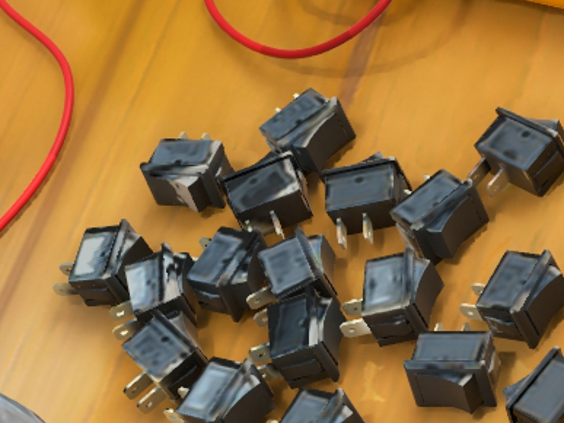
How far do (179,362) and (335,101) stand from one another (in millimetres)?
90

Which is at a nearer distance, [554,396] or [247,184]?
[554,396]

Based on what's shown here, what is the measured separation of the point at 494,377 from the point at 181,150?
125 millimetres

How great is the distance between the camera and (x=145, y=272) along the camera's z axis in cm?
76.4

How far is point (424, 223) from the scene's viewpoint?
744 mm

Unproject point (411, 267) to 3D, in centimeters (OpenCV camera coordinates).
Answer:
(3.3, 1.4, 73.4)

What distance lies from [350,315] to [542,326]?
0.052 m

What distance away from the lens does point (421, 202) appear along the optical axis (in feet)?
2.464

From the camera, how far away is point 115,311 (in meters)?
0.766

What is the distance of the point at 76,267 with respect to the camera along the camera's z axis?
30.45 inches

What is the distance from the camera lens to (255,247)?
758 mm

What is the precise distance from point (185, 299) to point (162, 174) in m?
0.045

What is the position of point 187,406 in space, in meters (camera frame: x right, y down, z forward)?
(-0.024, 0.049, 0.728)

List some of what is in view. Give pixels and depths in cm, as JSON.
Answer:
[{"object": "switch", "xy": [426, 228], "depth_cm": 74.5}]

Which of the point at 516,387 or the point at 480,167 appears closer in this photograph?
the point at 516,387

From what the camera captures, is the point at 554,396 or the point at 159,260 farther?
the point at 159,260

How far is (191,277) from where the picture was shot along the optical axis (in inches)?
29.83

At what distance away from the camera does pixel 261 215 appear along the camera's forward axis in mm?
771
